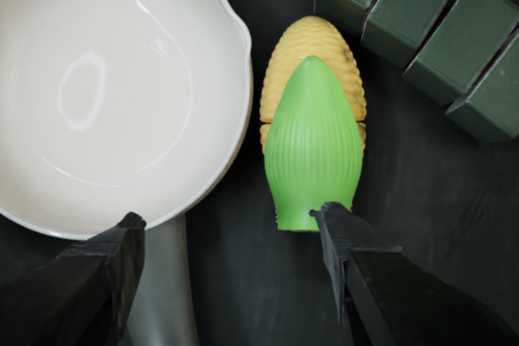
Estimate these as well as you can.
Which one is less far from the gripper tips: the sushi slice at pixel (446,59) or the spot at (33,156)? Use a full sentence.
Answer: Of the sushi slice at pixel (446,59) and the spot at (33,156), the one with less distance to the fingertips is the sushi slice at pixel (446,59).
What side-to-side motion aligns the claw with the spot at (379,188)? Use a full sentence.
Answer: Taken left-right from the claw, the spot at (379,188) is located 0.054m to the right.
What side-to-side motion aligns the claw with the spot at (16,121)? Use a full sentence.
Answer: The lateral shift required before the jaws line up with the spot at (16,121) is 0.094m to the left.
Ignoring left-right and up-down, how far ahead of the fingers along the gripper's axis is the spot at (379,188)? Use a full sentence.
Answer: Depth-wise, along the approach, the spot at (379,188) lies in front of the fingers by 0.072m.
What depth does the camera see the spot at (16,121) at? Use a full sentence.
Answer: The spot at (16,121) has a depth from the camera of 0.249m.
